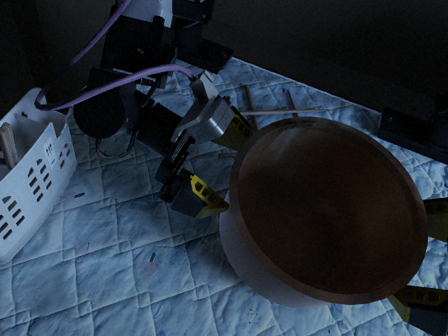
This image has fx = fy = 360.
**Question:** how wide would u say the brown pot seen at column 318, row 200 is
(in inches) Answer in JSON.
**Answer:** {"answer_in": 9.3}

